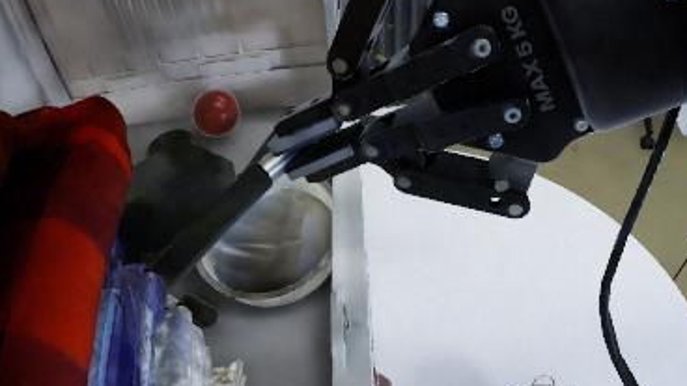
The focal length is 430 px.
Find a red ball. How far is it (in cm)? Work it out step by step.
Pixel: (223, 116)
Endpoints: (215, 89), (215, 135)
Size in pixels = 135 − 89 = 46 px
True size ≈ 3.6 cm
Distance = focal length × true size / size in pixels = 430 × 3.6 / 46 = 33.7 cm
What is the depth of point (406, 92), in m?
0.15
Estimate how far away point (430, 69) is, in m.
0.14
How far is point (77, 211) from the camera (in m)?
0.12
